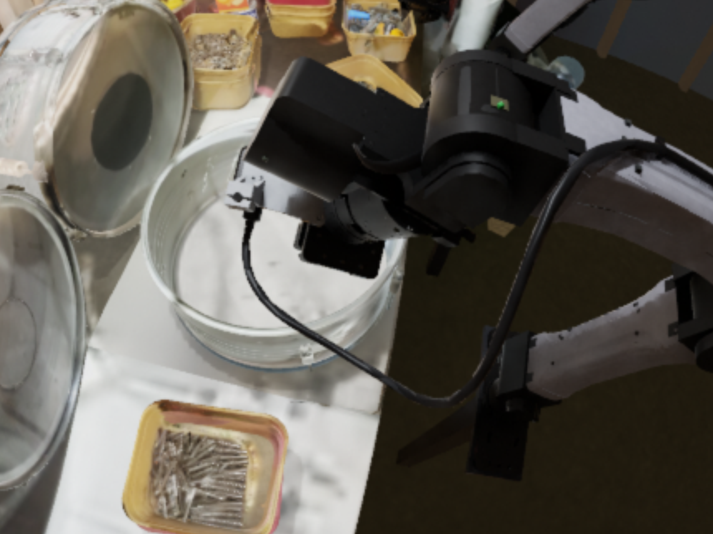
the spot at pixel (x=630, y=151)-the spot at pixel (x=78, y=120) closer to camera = spot at pixel (x=630, y=151)
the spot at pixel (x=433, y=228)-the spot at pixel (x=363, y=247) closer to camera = spot at pixel (x=433, y=228)
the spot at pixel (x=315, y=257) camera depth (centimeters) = 36.4
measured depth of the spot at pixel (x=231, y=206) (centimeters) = 33.1
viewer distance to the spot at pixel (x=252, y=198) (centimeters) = 32.8
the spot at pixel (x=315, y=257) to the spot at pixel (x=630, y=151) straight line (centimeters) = 23.5
